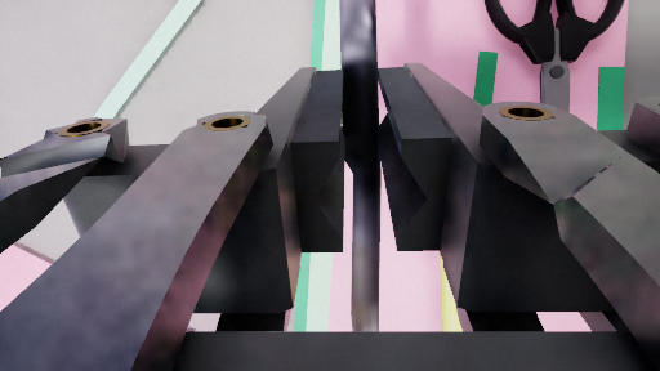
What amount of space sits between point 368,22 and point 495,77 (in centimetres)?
10.0

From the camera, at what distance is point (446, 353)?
0.075 feet

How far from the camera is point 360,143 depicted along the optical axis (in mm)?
107

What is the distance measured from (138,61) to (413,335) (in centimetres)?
21.1

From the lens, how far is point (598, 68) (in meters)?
0.178

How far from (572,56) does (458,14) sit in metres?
0.055

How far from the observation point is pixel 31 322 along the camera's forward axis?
2.0cm

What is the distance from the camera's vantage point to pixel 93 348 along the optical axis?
0.061 ft

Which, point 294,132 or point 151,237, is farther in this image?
point 294,132

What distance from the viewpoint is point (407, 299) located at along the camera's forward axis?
0.184 metres

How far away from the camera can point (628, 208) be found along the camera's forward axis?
2.7cm

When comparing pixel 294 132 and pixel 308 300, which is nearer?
pixel 294 132

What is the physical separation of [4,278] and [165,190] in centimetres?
23.2

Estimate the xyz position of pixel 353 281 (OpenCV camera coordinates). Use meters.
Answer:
(0.007, 0.028, 0.110)

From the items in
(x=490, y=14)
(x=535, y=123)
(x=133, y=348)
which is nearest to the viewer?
(x=133, y=348)

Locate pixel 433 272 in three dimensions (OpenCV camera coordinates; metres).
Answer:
(0.050, 0.042, 0.183)

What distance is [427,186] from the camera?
0.199ft
